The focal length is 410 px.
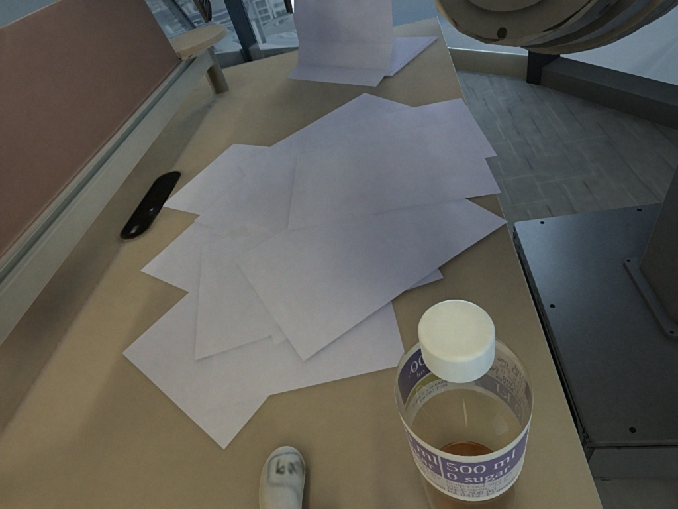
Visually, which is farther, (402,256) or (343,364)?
(402,256)

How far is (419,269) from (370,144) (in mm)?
309

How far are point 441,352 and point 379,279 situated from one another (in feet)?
1.05

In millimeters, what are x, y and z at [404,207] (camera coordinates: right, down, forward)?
(89, -65, 558)

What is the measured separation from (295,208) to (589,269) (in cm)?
62.5

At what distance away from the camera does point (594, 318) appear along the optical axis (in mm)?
755

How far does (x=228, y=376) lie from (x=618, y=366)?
0.64 meters

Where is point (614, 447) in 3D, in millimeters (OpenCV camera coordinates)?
(425, 297, 629)

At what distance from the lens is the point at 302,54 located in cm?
105.4

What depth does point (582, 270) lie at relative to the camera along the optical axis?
2.739ft

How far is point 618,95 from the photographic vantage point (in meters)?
1.86

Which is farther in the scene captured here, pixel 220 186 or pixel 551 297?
pixel 551 297

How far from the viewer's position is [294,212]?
24.06 inches

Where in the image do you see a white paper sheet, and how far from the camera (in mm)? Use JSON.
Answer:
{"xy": [355, 182], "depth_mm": 627}

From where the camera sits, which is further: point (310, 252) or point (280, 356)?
point (310, 252)

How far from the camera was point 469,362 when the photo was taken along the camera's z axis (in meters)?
0.15

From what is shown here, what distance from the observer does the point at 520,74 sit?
7.697 ft

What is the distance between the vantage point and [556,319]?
773 millimetres
